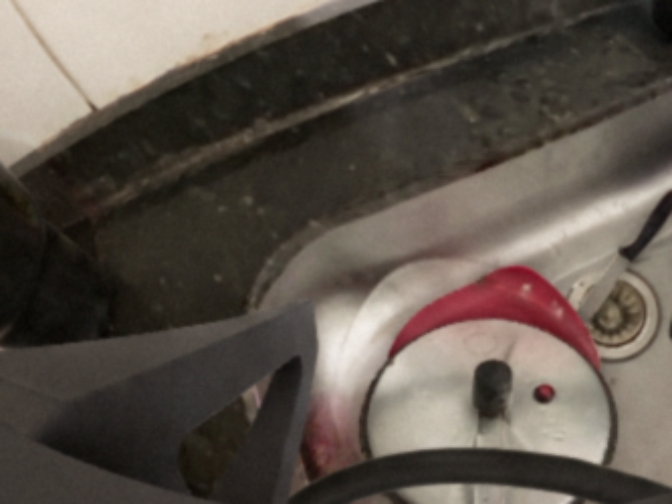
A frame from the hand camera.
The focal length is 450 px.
camera to the red plate at (525, 307) longer than camera to the black faucet at (501, 462)?
=> Yes
Which object, the spot at pixel (412, 502) or the spot at pixel (366, 476), has more distance to the camera?
=> spot at pixel (412, 502)
In this image, which is closer: the spot at pixel (600, 311) or the spot at pixel (432, 39)?
=> spot at pixel (432, 39)
Which is farther away in this picture, the spot at pixel (315, 390) or the spot at pixel (299, 361)?
=> spot at pixel (315, 390)
What's the camera's distance to the spot at pixel (89, 200) in centimeters?
=> 37.6
